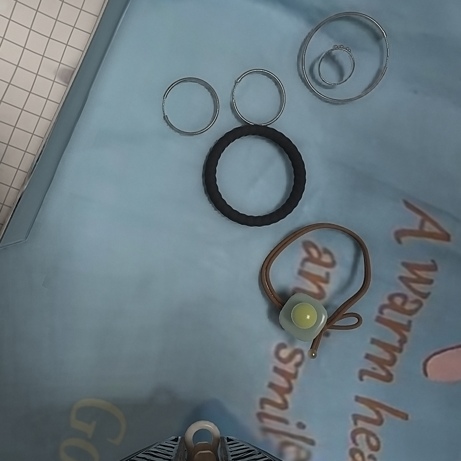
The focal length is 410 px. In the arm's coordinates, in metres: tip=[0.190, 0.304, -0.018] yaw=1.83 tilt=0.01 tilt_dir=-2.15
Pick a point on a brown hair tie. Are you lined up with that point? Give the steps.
Brown hair tie: at (301, 317)
Spot straight below the gripper: (205, 391)
Offset right in the image ≈ 0.045 m
Offset up in the image ≈ 0.044 m
Image right, in the arm's axes = (cos(yaw), sin(yaw)) = (cos(1.83), sin(1.83)) = (-0.256, 0.967)
Image up, in the arm's axes = (-sin(yaw), cos(yaw)) = (-0.967, -0.256)
Move = offset right × image right + offset up × image up = 0.045 × (-0.256, 0.967) + 0.044 × (-0.967, -0.256) = (-0.054, 0.032) m
Target = tip + move = (0.190, 0.304) + (-0.054, 0.032) = (0.136, 0.336) m
Length of the move = √((-0.054)² + 0.032²) = 0.063 m
Lined up (within 0.02 m)? 0.063 ≥ 0.02, so no
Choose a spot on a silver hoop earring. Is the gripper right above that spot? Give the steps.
Silver hoop earring: at (316, 28)
Spot straight below the gripper: (205, 391)
Offset right in the image ≈ 0.059 m
Offset up in the image ≈ 0.191 m
Image right, in the arm's axes = (cos(yaw), sin(yaw)) = (cos(1.83), sin(1.83)) = (-0.256, 0.967)
Image up, in the arm's axes = (-sin(yaw), cos(yaw)) = (-0.967, -0.256)
Move = offset right × image right + offset up × image up = 0.059 × (-0.256, 0.967) + 0.191 × (-0.967, -0.256) = (-0.200, 0.008) m
Target = tip + move = (0.190, 0.304) + (-0.200, 0.008) = (-0.010, 0.312) m
Length of the move = √((-0.200)² + 0.008²) = 0.200 m
Lined up (within 0.02 m)? 0.200 ≥ 0.02, so no
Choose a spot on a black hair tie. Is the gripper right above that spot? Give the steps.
Black hair tie: at (227, 212)
Spot straight below the gripper: (205, 391)
Offset right in the image ≈ 0.011 m
Offset up in the image ≈ 0.093 m
Image right, in the arm's axes = (cos(yaw), sin(yaw)) = (cos(1.83), sin(1.83)) = (-0.256, 0.967)
Image up, in the arm's axes = (-sin(yaw), cos(yaw)) = (-0.967, -0.256)
Move = offset right × image right + offset up × image up = 0.011 × (-0.256, 0.967) + 0.093 × (-0.967, -0.256) = (-0.093, -0.013) m
Target = tip + move = (0.190, 0.304) + (-0.093, -0.013) = (0.097, 0.291) m
Length of the move = √((-0.093)² + (-0.013)²) = 0.094 m
Lined up (within 0.02 m)? 0.094 ≥ 0.02, so no
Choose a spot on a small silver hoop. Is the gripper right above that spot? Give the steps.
Small silver hoop: at (272, 121)
Spot straight below the gripper: (205, 391)
Offset right in the image ≈ 0.036 m
Offset up in the image ≈ 0.143 m
Image right, in the arm's axes = (cos(yaw), sin(yaw)) = (cos(1.83), sin(1.83)) = (-0.256, 0.967)
Image up, in the arm's axes = (-sin(yaw), cos(yaw)) = (-0.967, -0.256)
Move = offset right × image right + offset up × image up = 0.036 × (-0.256, 0.967) + 0.143 × (-0.967, -0.256) = (-0.147, -0.002) m
Target = tip + move = (0.190, 0.304) + (-0.147, -0.002) = (0.043, 0.302) m
Length of the move = √((-0.147)² + (-0.002)²) = 0.147 m
Lined up (within 0.02 m)? 0.147 ≥ 0.02, so no
